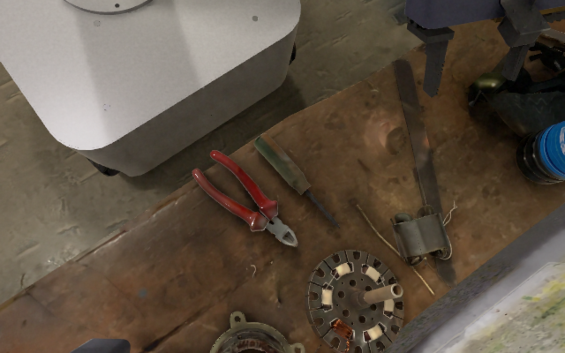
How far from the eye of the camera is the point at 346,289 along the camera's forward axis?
19.42 inches

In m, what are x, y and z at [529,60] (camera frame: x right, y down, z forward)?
(0.393, -0.185, 0.615)

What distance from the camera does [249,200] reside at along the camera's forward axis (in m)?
0.537

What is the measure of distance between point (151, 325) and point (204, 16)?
56.8 centimetres

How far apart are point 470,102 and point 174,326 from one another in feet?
1.741

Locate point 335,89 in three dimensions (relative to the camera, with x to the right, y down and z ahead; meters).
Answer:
(0.148, -0.245, 1.090)

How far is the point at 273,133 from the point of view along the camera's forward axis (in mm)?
558

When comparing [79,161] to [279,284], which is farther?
[79,161]

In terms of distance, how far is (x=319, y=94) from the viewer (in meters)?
1.083

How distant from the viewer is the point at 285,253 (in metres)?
0.529

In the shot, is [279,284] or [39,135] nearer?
[279,284]

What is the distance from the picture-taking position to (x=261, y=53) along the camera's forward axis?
765 millimetres

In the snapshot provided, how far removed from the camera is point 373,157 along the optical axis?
56.4cm

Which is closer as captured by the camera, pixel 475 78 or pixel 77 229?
pixel 475 78

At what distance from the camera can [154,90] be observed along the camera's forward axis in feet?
2.364

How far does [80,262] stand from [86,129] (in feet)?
0.951

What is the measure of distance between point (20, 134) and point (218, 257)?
2.572ft
